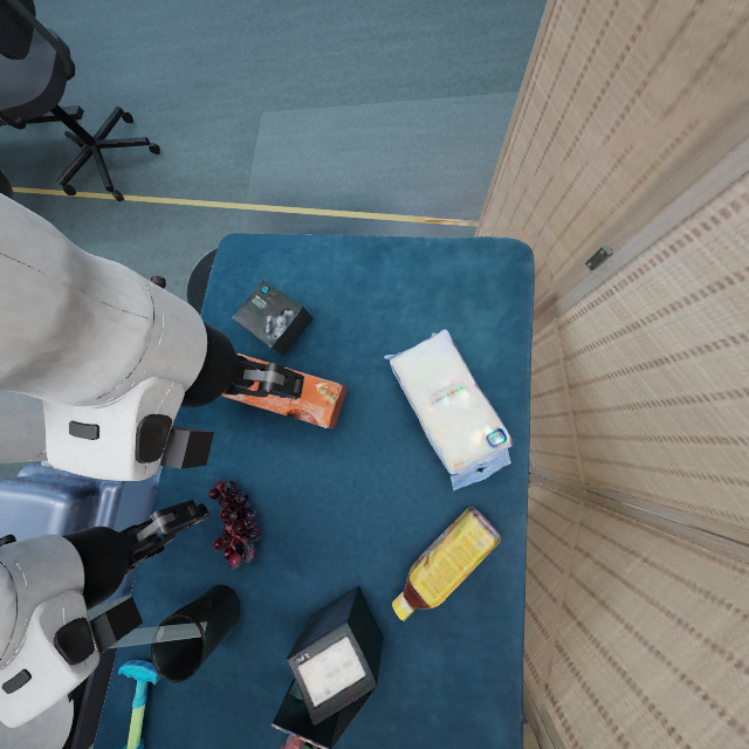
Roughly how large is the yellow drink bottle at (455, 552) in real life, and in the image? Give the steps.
Actual size ≈ 17.8 cm
Edge pixels: (407, 603), (487, 520)
Size in pixels = √((487 - 407)² + (603 - 520)²) = 115 px
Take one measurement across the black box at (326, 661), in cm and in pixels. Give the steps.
Actual size ≈ 12.8 cm
Edge pixels: (293, 645), (376, 686)
Size in pixels = √((376 - 293)² + (686 - 645)²) = 93 px
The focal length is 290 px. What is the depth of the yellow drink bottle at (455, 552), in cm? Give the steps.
Depth = focal length × actual size / size in pixels = 290 × 17.8 / 115 = 44.9 cm
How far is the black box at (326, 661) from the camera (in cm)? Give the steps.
Depth = focal length × actual size / size in pixels = 290 × 12.8 / 93 = 39.9 cm
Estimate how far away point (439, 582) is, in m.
0.443
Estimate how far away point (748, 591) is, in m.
0.384
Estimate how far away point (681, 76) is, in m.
0.335
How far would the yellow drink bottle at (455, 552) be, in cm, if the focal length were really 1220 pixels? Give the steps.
Depth = focal length × actual size / size in pixels = 1220 × 17.8 / 115 = 188.8 cm
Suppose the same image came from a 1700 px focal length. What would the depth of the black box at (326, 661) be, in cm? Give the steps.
Depth = focal length × actual size / size in pixels = 1700 × 12.8 / 93 = 234.0 cm
